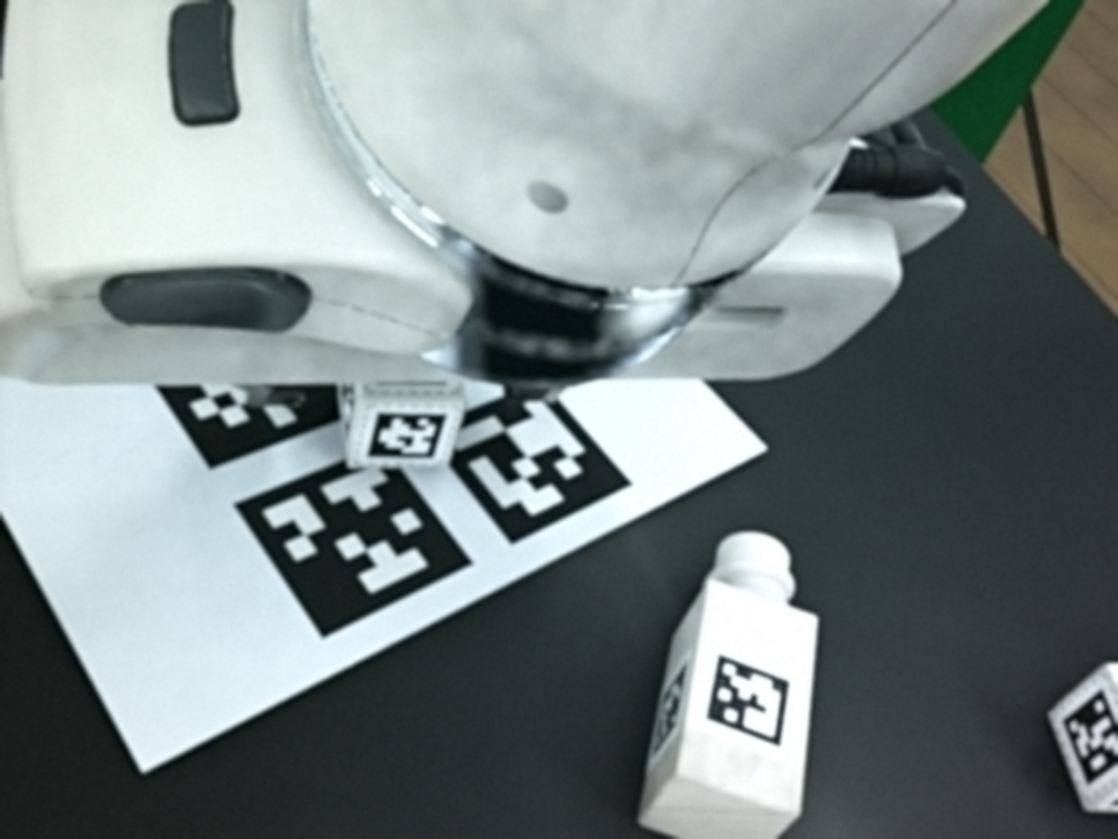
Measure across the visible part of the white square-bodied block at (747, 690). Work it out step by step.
Actual span ≈ 3.8 cm
Edge pixels: (666, 676), (809, 702)
Apparent span = sqrt((809 - 666)^2 + (702 - 676)^2) = 145 px
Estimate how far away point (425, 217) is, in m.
0.160
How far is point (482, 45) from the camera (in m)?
0.129
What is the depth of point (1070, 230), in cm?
198.4
